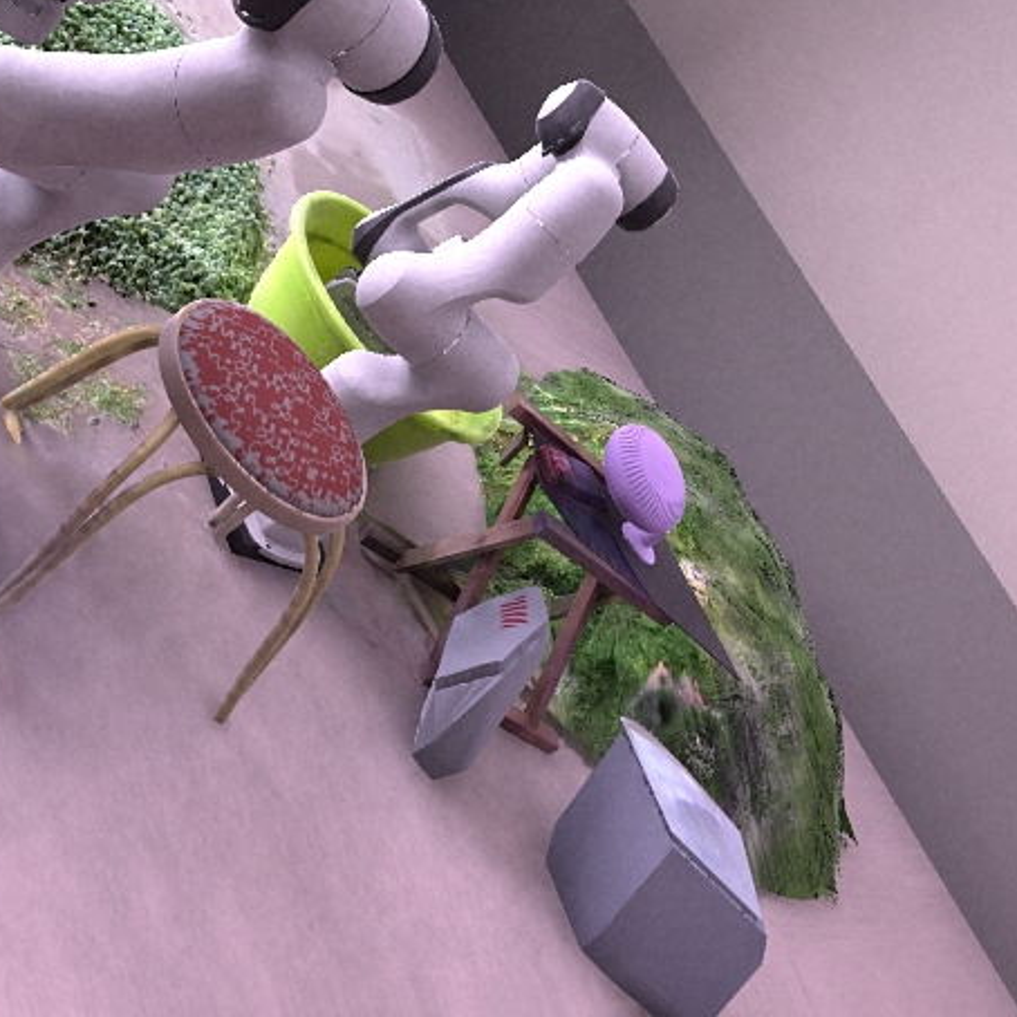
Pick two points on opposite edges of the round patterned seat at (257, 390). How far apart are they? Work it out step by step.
Real size ≈ 27.5 cm
Edges: (194, 311), (351, 508)
Size in the image = sqrt((351 - 194)^2 + (508 - 311)^2) = 252 px
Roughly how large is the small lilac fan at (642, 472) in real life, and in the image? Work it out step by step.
Real size ≈ 16.7 cm
Edges: (626, 425), (664, 537)
Size in the image = sqrt((664 - 626)^2 + (537 - 425)^2) = 118 px
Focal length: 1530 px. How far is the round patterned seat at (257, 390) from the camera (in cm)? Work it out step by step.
Distance from the camera = focal length * real size / size in the image = 1530 * 27.5 / 252 = 167.0 cm
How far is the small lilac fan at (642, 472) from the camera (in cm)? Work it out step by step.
Distance from the camera = focal length * real size / size in the image = 1530 * 16.7 / 118 = 216.5 cm
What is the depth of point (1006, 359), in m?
3.67
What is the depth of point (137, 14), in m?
2.44
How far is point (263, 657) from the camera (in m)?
1.74
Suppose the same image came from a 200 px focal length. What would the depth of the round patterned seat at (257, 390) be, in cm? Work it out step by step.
Distance from the camera = focal length * real size / size in the image = 200 * 27.5 / 252 = 21.8 cm
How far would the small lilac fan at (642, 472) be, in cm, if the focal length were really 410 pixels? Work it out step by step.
Distance from the camera = focal length * real size / size in the image = 410 * 16.7 / 118 = 58.0 cm
